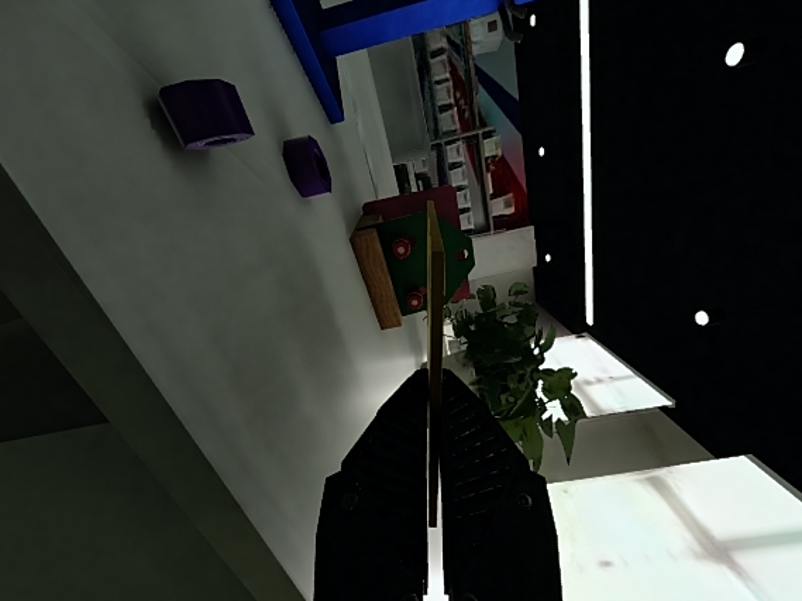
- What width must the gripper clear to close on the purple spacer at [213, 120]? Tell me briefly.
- Roughly 29 millimeters.
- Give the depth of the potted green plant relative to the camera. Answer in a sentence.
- The camera is 664 millimeters from the potted green plant.
